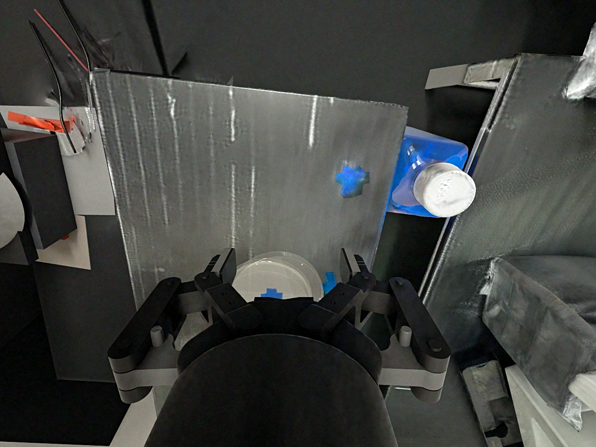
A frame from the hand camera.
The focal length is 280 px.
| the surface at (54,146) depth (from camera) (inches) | 14.6 |
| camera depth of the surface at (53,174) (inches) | 14.7 |
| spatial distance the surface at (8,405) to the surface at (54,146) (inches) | 20.6 |
